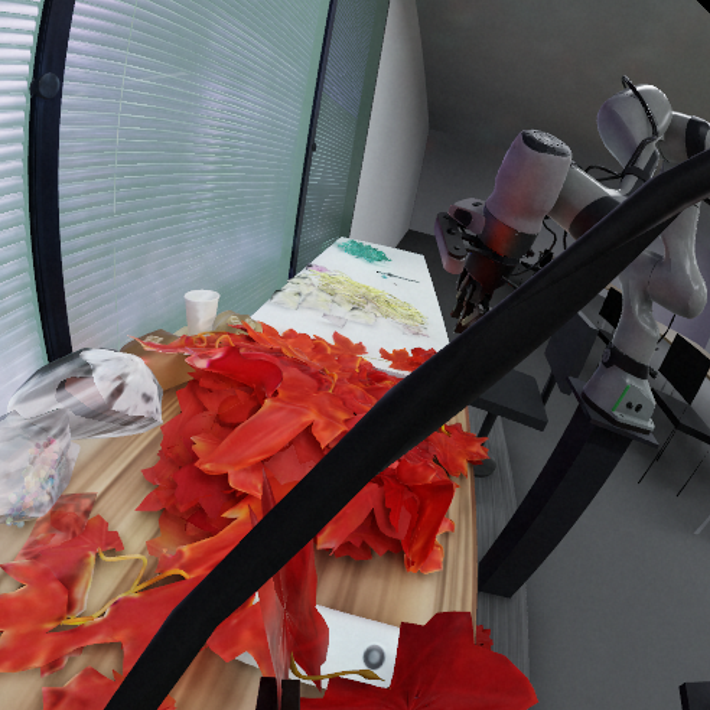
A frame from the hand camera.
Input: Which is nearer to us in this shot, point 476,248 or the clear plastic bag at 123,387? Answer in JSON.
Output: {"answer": "clear plastic bag at 123,387"}
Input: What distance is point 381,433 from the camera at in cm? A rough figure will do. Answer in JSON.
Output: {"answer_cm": 3}
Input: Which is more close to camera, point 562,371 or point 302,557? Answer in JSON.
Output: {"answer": "point 302,557"}
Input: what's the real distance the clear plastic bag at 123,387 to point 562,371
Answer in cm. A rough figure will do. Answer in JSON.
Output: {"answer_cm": 146}
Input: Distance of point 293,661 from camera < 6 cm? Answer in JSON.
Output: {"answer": false}
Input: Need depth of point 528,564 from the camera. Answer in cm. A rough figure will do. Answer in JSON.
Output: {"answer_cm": 106}
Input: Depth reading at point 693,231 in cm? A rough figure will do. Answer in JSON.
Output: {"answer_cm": 62}
